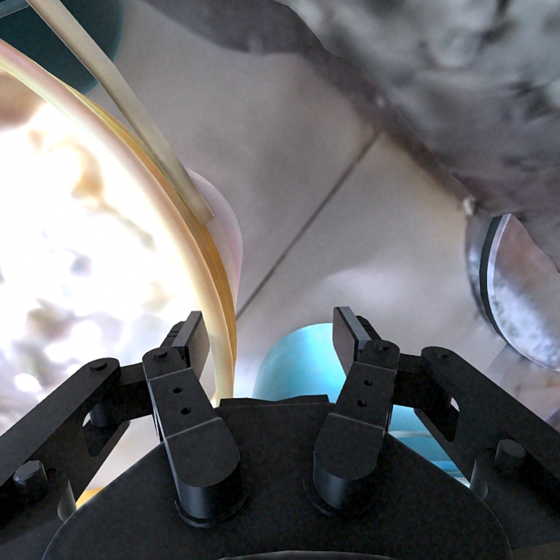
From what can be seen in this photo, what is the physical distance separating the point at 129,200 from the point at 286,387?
0.924 ft

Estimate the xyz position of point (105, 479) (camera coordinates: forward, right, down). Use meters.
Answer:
(0.238, -0.133, 0.152)

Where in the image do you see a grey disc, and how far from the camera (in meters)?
(518, 275), 0.501 meters

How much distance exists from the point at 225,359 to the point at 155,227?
0.09m

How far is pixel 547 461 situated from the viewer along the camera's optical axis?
67 millimetres

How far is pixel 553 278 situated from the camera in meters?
0.51

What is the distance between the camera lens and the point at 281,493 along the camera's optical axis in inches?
2.43

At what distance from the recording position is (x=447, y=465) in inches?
8.58

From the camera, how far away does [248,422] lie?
8.0 cm

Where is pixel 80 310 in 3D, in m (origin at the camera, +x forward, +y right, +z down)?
(0.186, -0.119, 0.018)

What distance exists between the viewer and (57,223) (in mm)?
163

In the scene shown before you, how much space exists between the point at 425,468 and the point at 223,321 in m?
0.09

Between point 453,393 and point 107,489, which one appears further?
point 453,393

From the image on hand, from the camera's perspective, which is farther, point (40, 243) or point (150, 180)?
point (40, 243)

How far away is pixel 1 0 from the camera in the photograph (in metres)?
0.25

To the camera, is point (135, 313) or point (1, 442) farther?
point (135, 313)

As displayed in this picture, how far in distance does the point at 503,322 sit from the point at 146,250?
570 millimetres

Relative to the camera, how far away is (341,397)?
0.261 feet
